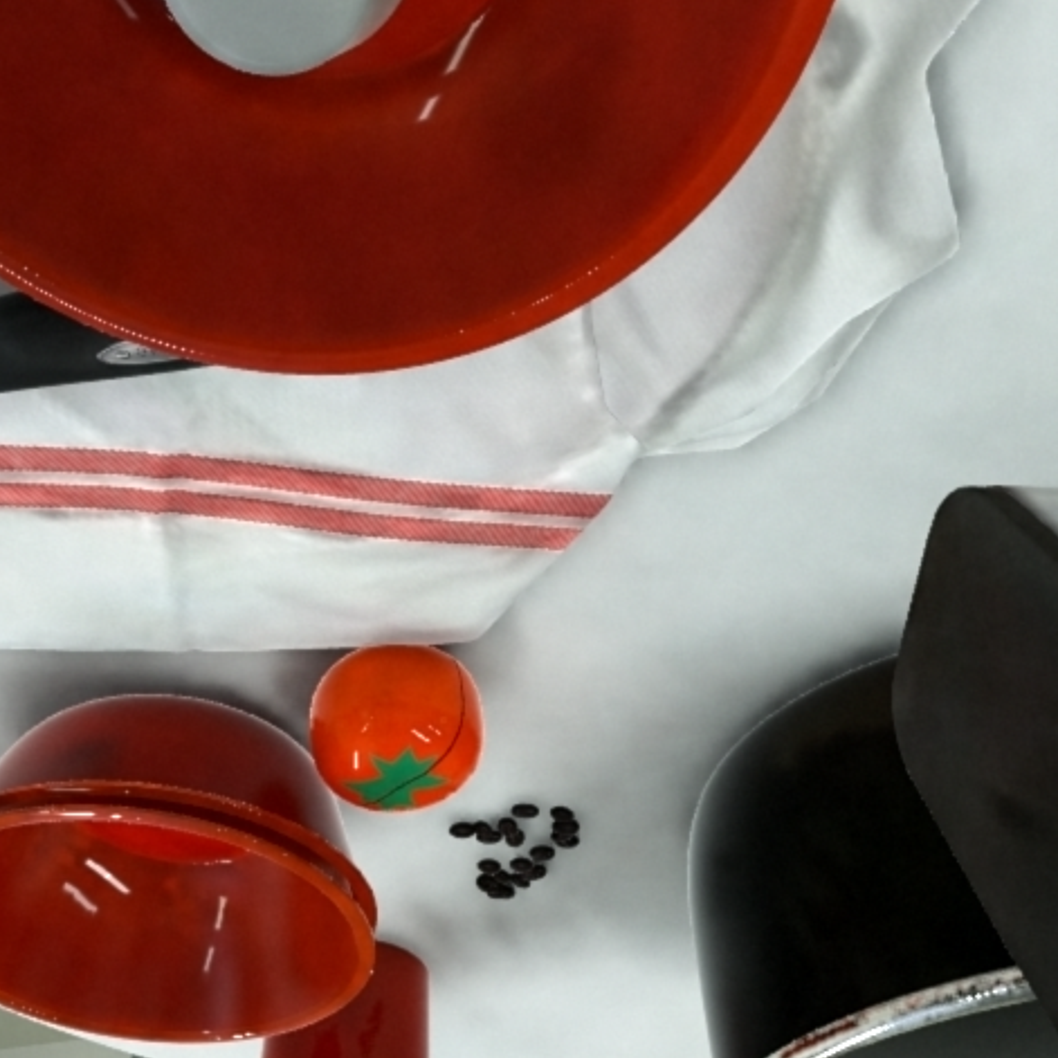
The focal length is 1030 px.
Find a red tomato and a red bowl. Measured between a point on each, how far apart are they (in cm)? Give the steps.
Red tomato: at (423, 749), depth ≈ 32.2 cm
Red bowl: at (234, 767), depth ≈ 33.7 cm
Offset across the image ≈ 6.3 cm
Depth offset = 33.7 - 32.2 = 1.5 cm
Total distance = √(offset across the image² + depth offset²) = √(6.3² + 1.5²) = 6.5 cm
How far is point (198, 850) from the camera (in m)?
0.413
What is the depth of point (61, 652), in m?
0.362
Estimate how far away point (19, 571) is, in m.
0.321
